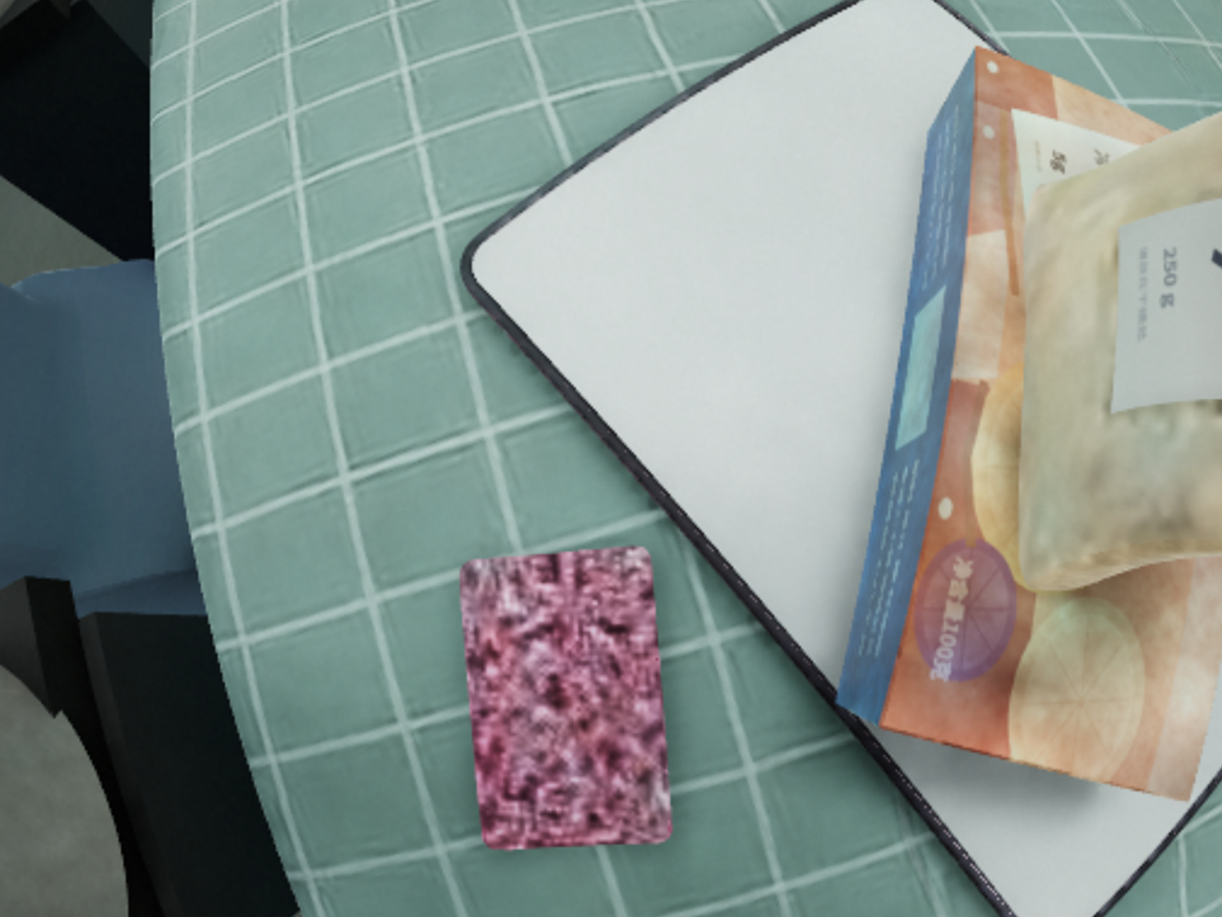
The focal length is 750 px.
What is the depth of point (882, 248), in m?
0.210
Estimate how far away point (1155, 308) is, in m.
0.115
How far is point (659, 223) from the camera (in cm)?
21.5
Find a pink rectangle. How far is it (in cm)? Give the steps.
Pixel: (577, 751)
Endpoints: (554, 554), (577, 846)
Size in the image = √((577 − 554)² + (846 − 554)²) = 293 px
Actual size ≈ 8.5 cm
Depth = focal length × actual size ÷ size in the image = 750 × 8.5 ÷ 293 = 21.8 cm
